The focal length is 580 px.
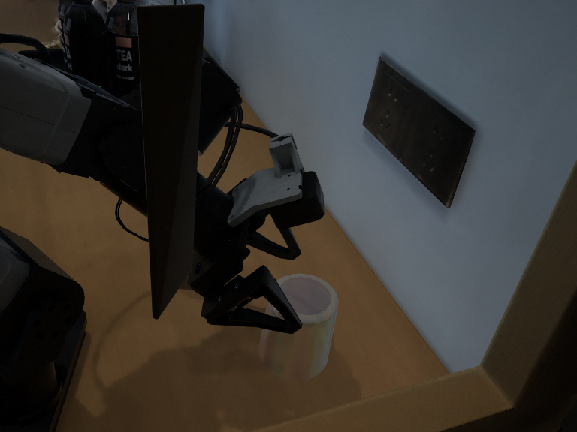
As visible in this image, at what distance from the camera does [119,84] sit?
39.30 inches

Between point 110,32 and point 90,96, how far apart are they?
64.3 centimetres

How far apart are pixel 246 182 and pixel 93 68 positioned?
0.562 metres

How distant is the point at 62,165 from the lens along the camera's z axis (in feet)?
1.225

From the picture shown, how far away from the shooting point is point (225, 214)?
0.488 metres

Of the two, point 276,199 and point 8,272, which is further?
point 276,199

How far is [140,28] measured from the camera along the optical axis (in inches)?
6.80

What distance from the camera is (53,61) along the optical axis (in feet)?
3.564

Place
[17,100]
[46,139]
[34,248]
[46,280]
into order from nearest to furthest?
[17,100] → [46,139] → [46,280] → [34,248]

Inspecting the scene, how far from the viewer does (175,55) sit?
0.630 feet

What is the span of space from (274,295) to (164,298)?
0.233 meters

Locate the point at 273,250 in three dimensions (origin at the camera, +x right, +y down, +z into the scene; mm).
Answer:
(-16, 35, 590)

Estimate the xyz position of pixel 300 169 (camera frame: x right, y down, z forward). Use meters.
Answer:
(0.010, -0.038, 0.479)

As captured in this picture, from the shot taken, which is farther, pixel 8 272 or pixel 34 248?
pixel 34 248

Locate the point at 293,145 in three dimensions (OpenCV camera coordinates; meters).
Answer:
(0.004, -0.058, 0.480)

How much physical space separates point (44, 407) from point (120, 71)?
0.656 m

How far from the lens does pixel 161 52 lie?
0.184m

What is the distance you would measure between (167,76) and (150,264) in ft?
0.246

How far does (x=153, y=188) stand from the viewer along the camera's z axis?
20.6 centimetres

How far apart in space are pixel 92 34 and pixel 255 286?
638 mm

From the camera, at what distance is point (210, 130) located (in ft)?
1.560

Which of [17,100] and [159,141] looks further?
[17,100]

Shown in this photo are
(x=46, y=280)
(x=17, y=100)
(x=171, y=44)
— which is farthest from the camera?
(x=46, y=280)
